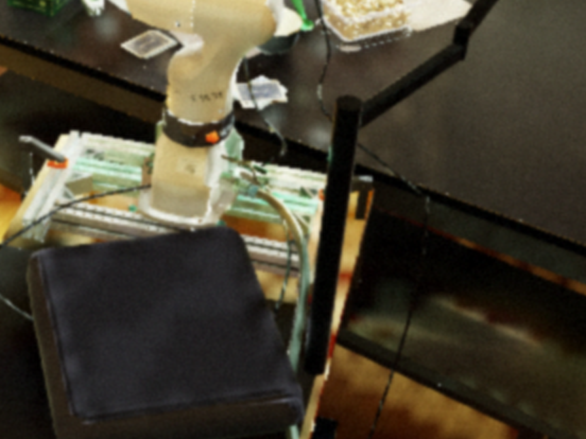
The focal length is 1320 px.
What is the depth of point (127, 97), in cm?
266.0
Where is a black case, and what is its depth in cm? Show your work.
Pixel: (189, 366)
Edges: (41, 360), (274, 320)
Span in the image = sqrt((274 - 41)^2 + (360 - 320)^2) = 236 px
Actual span ≈ 35.2 cm
Distance = focal length * actual span / span in the image = 1320 * 35.2 / 236 = 196.9 cm
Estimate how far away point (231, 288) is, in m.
2.03
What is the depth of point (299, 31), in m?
2.63
